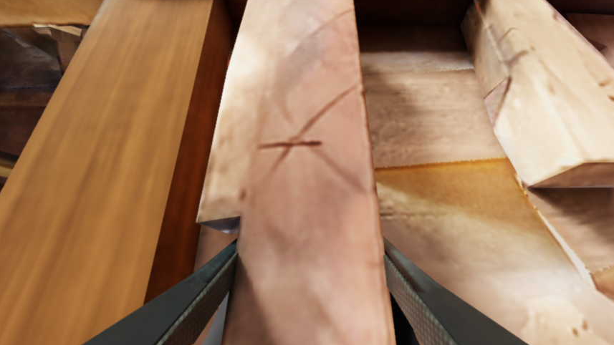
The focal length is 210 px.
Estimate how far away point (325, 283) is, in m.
0.07
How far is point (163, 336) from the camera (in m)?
0.04
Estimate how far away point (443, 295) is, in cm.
5.4
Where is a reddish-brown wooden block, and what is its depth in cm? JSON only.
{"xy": [295, 147], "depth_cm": 9.2}
